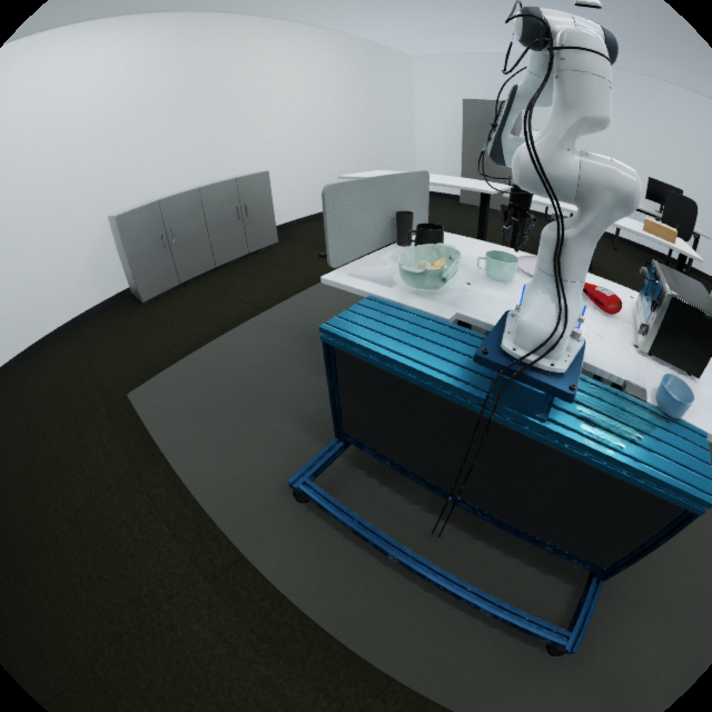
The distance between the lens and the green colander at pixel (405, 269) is 0.911 m.
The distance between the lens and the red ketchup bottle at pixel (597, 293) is 0.884 m.
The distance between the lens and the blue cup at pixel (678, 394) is 0.535 m.
